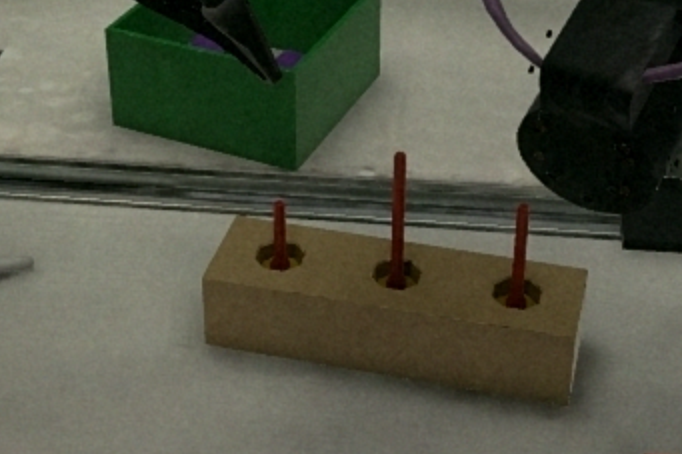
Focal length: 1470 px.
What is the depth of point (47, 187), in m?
0.93
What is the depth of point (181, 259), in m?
0.83
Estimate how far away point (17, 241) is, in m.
0.84
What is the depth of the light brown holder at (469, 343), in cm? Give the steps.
Physical span ≈ 19.1 cm
Opposite edges: (202, 279), (579, 338)
Apparent span = √((579 - 202)² + (338 - 279)²) = 382 px
Depth = focal length × physical span / apparent span = 1470 × 19.1 / 382 = 73.5 cm
